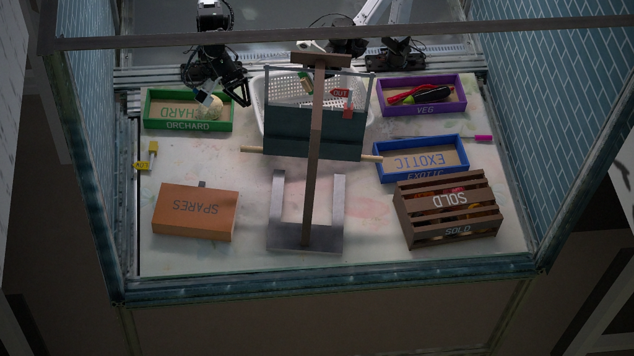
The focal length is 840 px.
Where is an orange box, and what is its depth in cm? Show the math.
Pixel: (168, 217)
Opposite edges: (156, 204), (236, 214)
Size in pixels = √((236 − 156)² + (214 − 204)²) = 81 px
Physical size ≈ 22.7 cm
Distance from the camera = focal length × physical size / size in pixels = 840 × 22.7 / 81 = 235.4 cm
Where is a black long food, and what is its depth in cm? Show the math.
Pixel: (433, 96)
Opposite edges: (403, 102), (450, 90)
Size in pixels = √((450 − 403)² + (102 − 90)²) = 49 px
Physical size ≈ 16.0 cm
Distance from the camera = focal length × physical size / size in pixels = 840 × 16.0 / 49 = 274.3 cm
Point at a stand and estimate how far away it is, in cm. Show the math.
Pixel: (335, 141)
Opposite edges: (240, 147), (383, 158)
Size in pixels = √((383 − 240)² + (158 − 147)²) = 143 px
Physical size ≈ 40.1 cm
Distance from the camera = focal length × physical size / size in pixels = 840 × 40.1 / 143 = 235.6 cm
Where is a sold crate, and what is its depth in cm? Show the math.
Pixel: (402, 202)
Opposite edges: (397, 217), (495, 201)
Size in pixels = √((495 − 397)² + (217 − 201)²) = 99 px
Physical size ≈ 28.2 cm
Distance from the camera = focal length × physical size / size in pixels = 840 × 28.2 / 99 = 239.3 cm
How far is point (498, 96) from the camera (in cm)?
273.5
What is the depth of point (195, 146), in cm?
255.3
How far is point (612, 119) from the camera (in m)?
1.91
